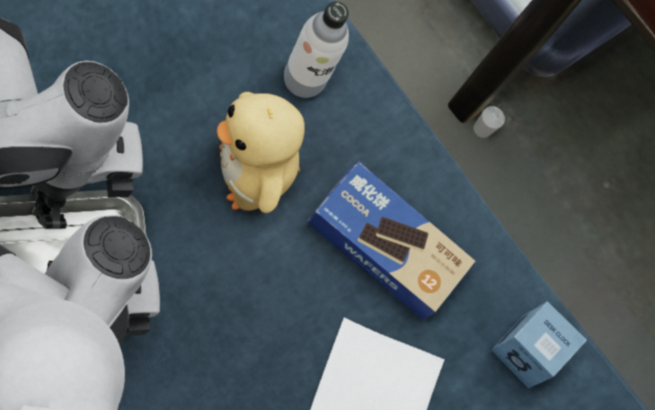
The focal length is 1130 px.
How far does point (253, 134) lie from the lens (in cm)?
136.5

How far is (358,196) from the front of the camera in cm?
152.6

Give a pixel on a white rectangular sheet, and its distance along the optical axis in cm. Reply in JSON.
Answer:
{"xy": [390, 390], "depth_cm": 149.6}

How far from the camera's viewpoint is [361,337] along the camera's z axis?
4.957ft

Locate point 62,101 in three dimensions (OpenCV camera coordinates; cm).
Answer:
(-26.8, -10.5, 113.7)

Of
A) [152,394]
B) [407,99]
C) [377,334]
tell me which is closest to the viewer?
[152,394]

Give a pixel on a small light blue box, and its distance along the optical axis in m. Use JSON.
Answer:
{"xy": [541, 329], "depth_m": 1.486}

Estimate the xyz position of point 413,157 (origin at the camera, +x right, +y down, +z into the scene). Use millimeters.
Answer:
(123, -67, 1618)

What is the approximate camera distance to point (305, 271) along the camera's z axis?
1525 millimetres

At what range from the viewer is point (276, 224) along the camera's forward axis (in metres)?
1.54

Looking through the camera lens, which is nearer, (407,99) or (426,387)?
(426,387)

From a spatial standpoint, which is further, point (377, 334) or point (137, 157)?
point (377, 334)

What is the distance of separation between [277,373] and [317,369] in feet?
0.18

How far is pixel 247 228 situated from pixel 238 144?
0.596 ft

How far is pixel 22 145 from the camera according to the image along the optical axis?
1.14 m

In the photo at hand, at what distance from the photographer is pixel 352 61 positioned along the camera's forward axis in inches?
64.77

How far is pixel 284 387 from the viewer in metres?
1.47

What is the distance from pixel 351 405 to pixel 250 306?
0.19m

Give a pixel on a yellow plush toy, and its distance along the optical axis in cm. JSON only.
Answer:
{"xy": [273, 139], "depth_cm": 137.0}

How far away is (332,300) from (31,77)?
0.53m

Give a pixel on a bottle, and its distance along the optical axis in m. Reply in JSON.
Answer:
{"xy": [327, 52], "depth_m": 1.471}
